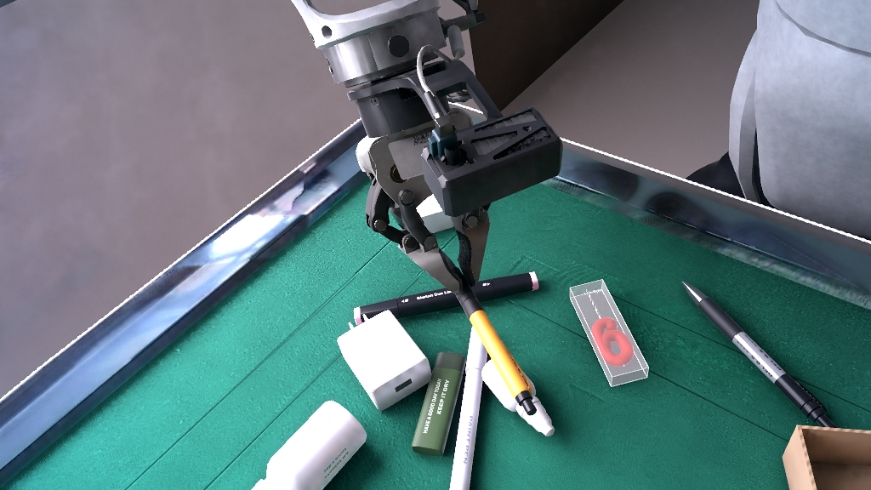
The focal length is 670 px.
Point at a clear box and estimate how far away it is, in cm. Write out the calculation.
Position in the image: (594, 317)
Edge pixels: (590, 341), (626, 324)
Size in the image = sqrt((626 - 590)^2 + (341 - 324)^2) = 40 px
Real size: about 3.0 cm
Distance from the camera = focal length * real size / size in the image = 670 * 3.0 / 40 = 50.2 cm
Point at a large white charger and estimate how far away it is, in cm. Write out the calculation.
Position in the image: (390, 350)
Edge pixels: (362, 323), (409, 394)
Size in the image = sqrt((409 - 362)^2 + (394 - 323)^2) = 85 px
Real size: about 6.5 cm
Distance from the camera = focal length * real size / size in the image = 670 * 6.5 / 85 = 51.2 cm
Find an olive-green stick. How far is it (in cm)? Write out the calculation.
Position in the image: (434, 424)
Edge pixels: (426, 454), (451, 352)
Size in the image = sqrt((451 - 426)^2 + (454 - 352)^2) = 105 px
Real size: about 8.1 cm
Distance from the camera = focal length * real size / size in the image = 670 * 8.1 / 105 = 51.7 cm
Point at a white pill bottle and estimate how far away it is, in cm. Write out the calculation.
Position in the image: (322, 456)
Edge pixels: (288, 439), (330, 480)
Size in the image = sqrt((330 - 288)^2 + (480 - 439)^2) = 59 px
Real size: about 3.9 cm
Distance from the camera = focal length * real size / size in the image = 670 * 3.9 / 59 = 44.3 cm
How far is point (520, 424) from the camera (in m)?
0.478
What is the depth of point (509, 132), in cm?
34.5
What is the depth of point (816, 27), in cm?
48.4
